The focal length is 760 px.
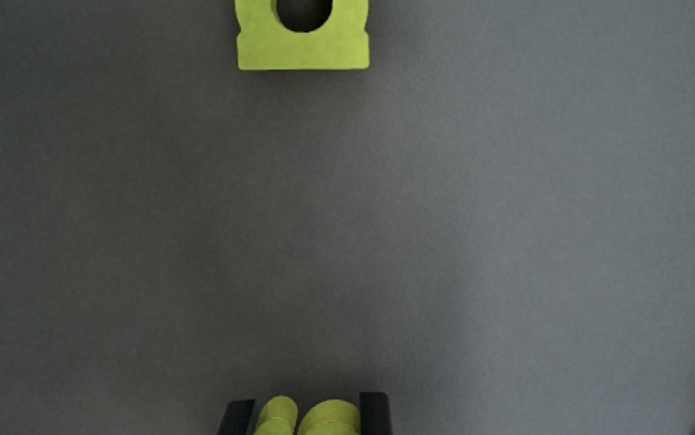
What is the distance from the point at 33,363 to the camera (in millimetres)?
172

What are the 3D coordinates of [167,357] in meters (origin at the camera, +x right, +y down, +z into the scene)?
(-0.040, 0.031, 0.171)

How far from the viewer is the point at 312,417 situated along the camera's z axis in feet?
0.530

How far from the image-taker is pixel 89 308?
0.554ft

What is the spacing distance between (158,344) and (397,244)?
57 millimetres

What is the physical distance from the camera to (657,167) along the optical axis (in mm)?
162

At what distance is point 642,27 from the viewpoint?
155 millimetres

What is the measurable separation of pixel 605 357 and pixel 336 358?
6.1 centimetres

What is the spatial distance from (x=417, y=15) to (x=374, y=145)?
0.028m

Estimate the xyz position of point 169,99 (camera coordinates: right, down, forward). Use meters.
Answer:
(-0.037, -0.024, 0.159)

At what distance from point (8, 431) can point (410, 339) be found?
3.65 inches

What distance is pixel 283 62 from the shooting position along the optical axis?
14.6cm

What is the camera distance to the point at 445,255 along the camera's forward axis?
0.166 metres

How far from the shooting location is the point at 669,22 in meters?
0.155

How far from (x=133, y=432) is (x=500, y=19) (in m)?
0.122

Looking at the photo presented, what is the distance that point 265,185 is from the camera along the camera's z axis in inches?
6.42

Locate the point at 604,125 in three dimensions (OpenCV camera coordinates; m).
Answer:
(0.055, -0.020, 0.160)
